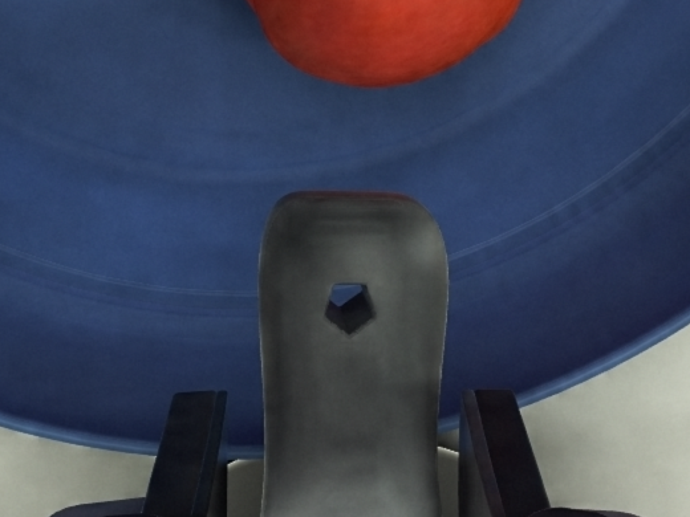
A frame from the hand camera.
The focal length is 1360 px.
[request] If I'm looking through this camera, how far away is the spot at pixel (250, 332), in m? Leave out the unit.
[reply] 0.246
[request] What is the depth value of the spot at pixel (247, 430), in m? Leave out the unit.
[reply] 0.232
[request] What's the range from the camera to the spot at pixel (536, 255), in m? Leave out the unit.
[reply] 0.241
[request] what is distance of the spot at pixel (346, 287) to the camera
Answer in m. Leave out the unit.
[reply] 0.247
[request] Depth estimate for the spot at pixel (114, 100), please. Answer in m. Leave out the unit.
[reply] 0.240
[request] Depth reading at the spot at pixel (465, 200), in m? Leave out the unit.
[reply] 0.244
